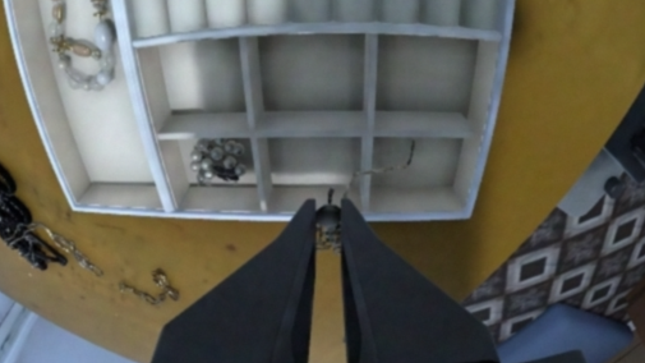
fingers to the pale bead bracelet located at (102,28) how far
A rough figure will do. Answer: 12cm
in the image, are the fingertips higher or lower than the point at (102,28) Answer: lower
